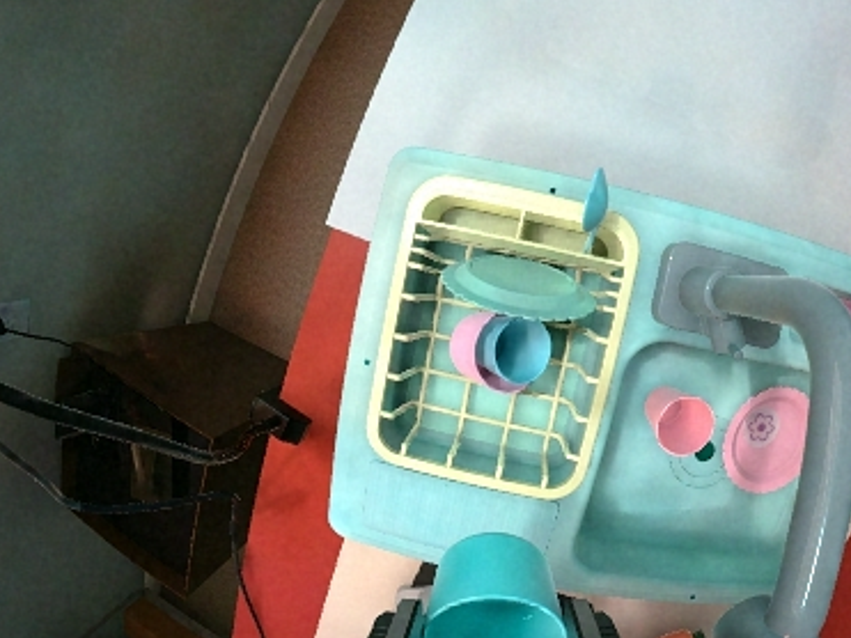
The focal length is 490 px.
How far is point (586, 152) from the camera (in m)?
0.384
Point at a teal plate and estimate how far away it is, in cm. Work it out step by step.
Pixel: (492, 281)
Opposite edges: (443, 272), (595, 303)
Span in pixels = sqrt((595 - 443)^2 + (303 - 272)^2) = 155 px
Actual span: about 8.9 cm
Depth = focal length * actual span / span in pixels = 490 * 8.9 / 155 = 28.1 cm
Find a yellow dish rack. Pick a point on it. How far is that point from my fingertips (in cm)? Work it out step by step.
Where the fingertips would meet: pixel (493, 629), depth: about 13.6 cm
Yellow dish rack: pixel (547, 237), depth: about 31.3 cm
Ahead = object depth - fingertip depth = 31.3 - 13.6 = 17.7 cm
Right of the fingertips: about 3.4 cm
Down from the fingertips: about -15.1 cm
Straight-line distance = sqrt(ahead^2 + right^2 + down^2) = sqrt(17.7^2 + 3.4^2 + (-15.1)^2) = 23.5 cm
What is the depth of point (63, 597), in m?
0.756
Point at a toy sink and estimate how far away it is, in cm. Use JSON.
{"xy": [693, 301], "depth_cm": 24.1}
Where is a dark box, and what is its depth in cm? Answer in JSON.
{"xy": [164, 418], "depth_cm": 69.8}
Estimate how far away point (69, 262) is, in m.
0.648
